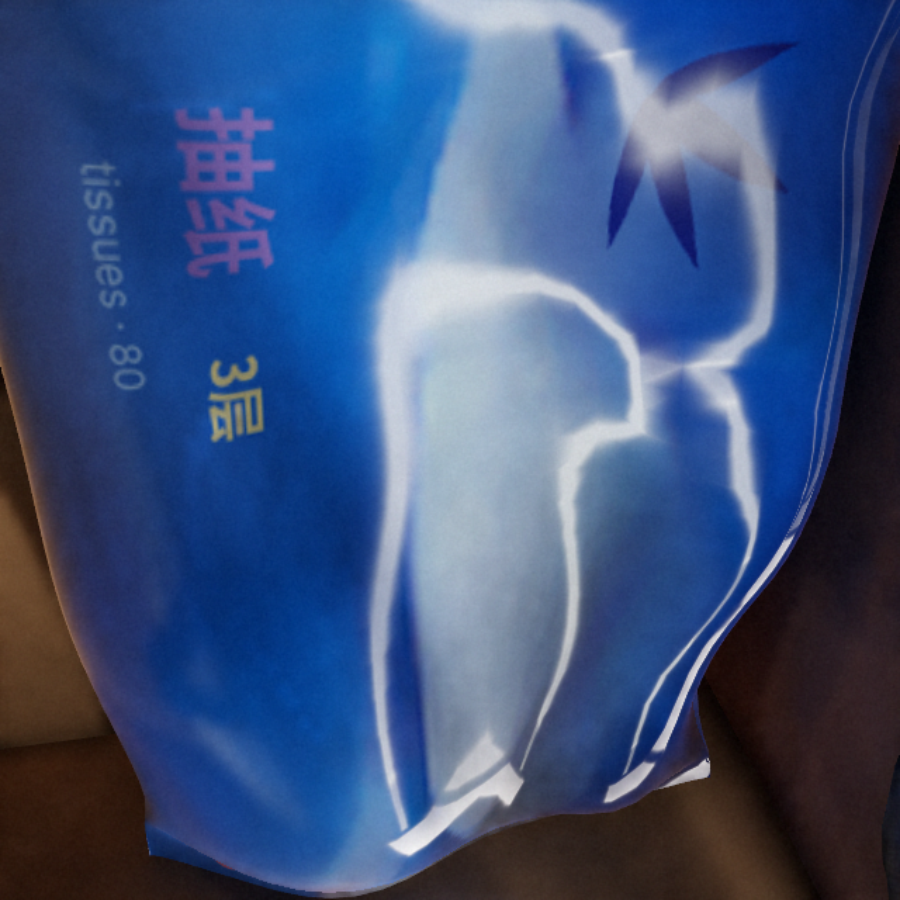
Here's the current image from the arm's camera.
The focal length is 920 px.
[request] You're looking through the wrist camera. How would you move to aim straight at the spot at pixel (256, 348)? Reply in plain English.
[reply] To aim the arm at the spot at pixel (256, 348), jog it 1.7 cm left and 4.5 cm up.
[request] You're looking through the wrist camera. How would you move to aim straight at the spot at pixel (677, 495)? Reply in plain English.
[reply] To aim the arm at the spot at pixel (677, 495), jog it 2.9 cm right and 2.6 cm up.
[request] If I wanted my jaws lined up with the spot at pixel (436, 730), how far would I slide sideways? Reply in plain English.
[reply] The left-right offset of the spot at pixel (436, 730) with respect to the end effector is 0.1 cm right.
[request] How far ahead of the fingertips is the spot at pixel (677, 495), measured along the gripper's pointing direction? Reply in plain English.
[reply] The forward distance from the fingertips along the gripper's pointing direction to the spot at pixel (677, 495) is 2.5 cm.
